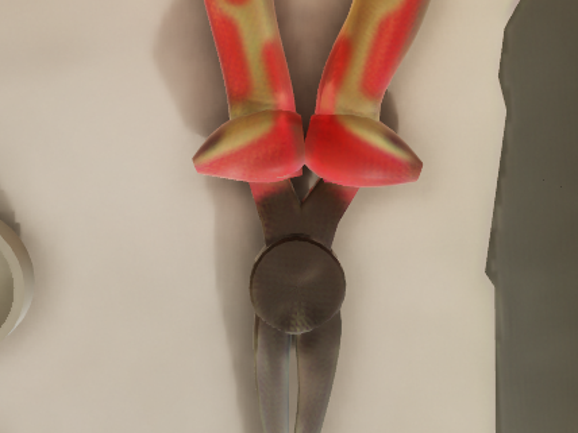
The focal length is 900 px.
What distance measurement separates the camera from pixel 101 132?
0.182m

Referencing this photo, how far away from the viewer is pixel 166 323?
0.621 feet

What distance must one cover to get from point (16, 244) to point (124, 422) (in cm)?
4.6

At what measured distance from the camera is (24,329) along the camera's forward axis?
7.47 inches

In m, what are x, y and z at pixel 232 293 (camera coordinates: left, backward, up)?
(0.012, -0.188, -0.016)

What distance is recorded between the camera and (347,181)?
0.551 feet

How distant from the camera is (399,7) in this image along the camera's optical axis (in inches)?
6.50

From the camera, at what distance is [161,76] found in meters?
0.180

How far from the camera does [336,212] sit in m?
0.172

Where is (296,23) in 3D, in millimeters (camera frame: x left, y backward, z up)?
(-1, -178, 38)

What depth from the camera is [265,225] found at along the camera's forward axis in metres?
0.173

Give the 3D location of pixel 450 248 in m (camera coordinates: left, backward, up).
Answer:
(-0.033, -0.186, -0.007)

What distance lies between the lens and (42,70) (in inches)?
7.10
